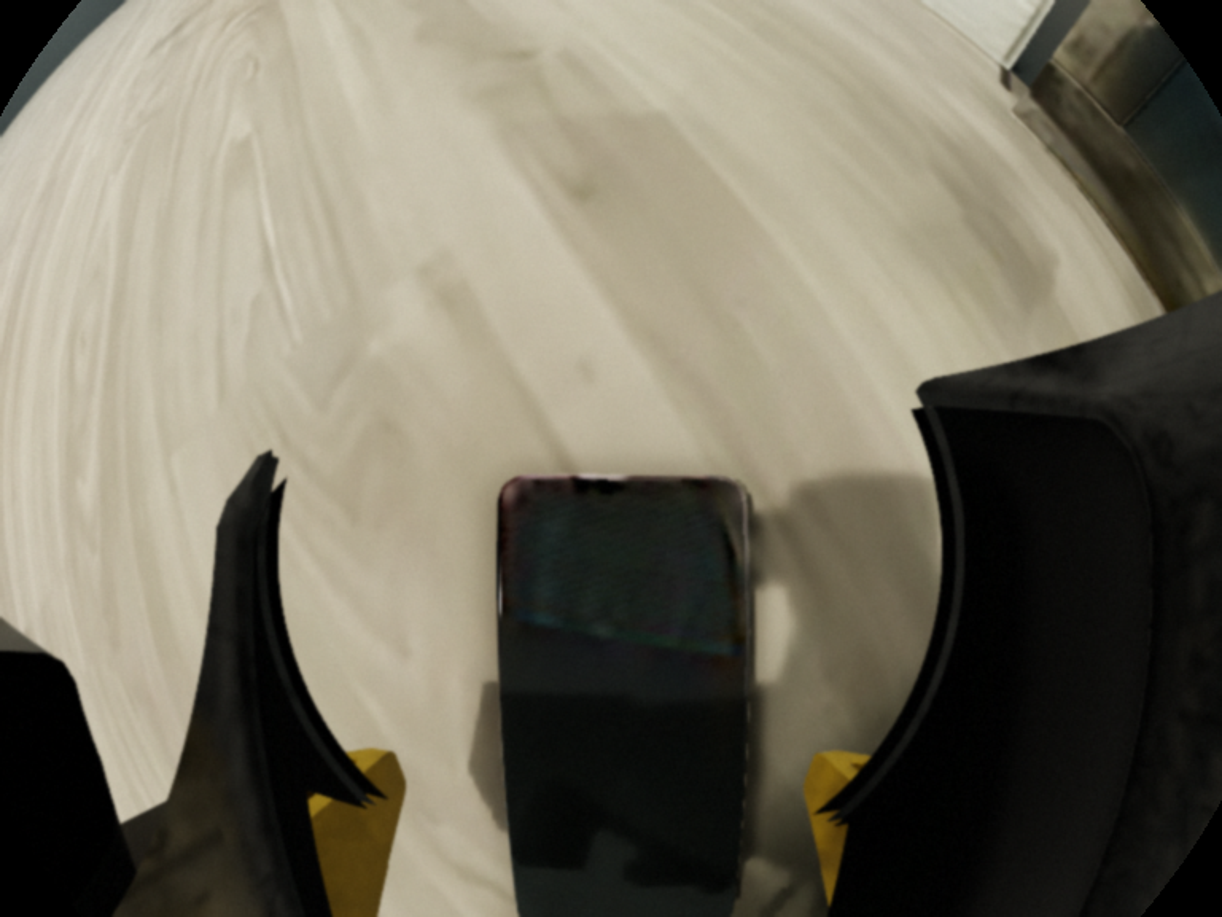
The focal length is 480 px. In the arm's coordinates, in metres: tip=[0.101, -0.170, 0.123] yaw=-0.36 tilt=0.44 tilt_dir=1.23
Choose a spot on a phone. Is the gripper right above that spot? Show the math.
Phone: pixel (627, 608)
Spot straight below the gripper: (606, 732)
Gap right in the picture ≈ 0.006 m
Gap up in the picture ≈ 0.038 m
Picture right, in the arm's axes = (cos(yaw), sin(yaw)) = (cos(-0.36), sin(-0.36)) = (0.936, -0.352)
Picture up, in the arm's axes = (-sin(yaw), cos(yaw)) = (0.352, 0.936)
Move = gap right × picture right + gap up × picture up = 0.006 × (0.936, -0.352) + 0.038 × (0.352, 0.936) = (0.019, 0.033) m
Goal = tip + move = (0.101, -0.170) + (0.019, 0.033) = (0.120, -0.137) m
Distance to move = √(0.019² + 0.033²) = 0.038 m
Lined up (within 0.02 m)? 0.038 ≥ 0.02, so no
